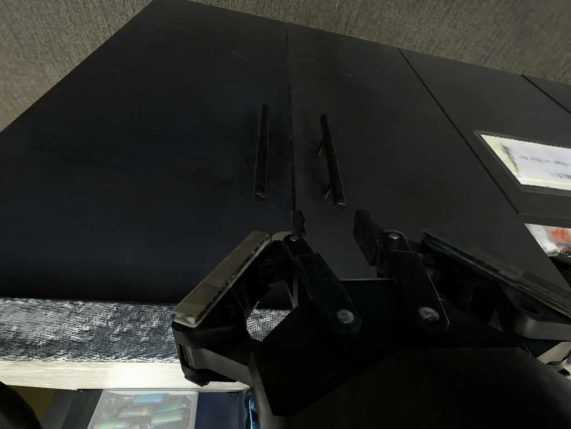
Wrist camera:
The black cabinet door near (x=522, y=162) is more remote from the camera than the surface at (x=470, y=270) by 12.3 in.
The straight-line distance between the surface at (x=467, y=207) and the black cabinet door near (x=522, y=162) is 8.1 in.
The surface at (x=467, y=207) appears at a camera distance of 12.7 in.
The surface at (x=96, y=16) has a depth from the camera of 27.7 in.
